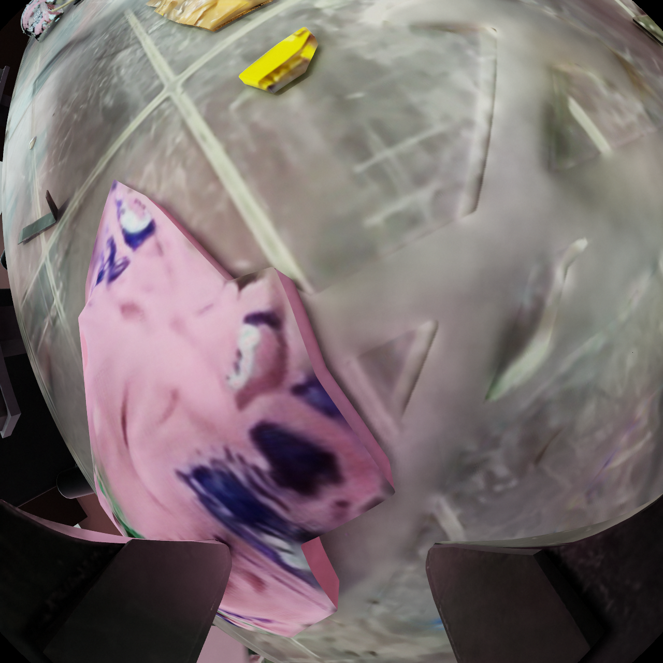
**Which one is deeper in the image, the metal bracket strip at (42, 221) or the pink printed rag at (192, 338)?**
metal bracket strip

**Which one is farther, camera-wise: pixel (150, 225) or pixel (516, 573)?**
pixel (150, 225)

**camera to pixel (441, 567) distance pls
Answer in centimeters. Leave out the unit.**
6.5

**How far does pixel (163, 316) sit from the metal bracket strip at (42, 221)? Answer in centimeters. Leave out the unit.**
16.9

**What's the 3D distance the pink printed rag at (192, 338) to pixel (441, 567)? Answer in centimeters. Leave out the unit.**
10.2

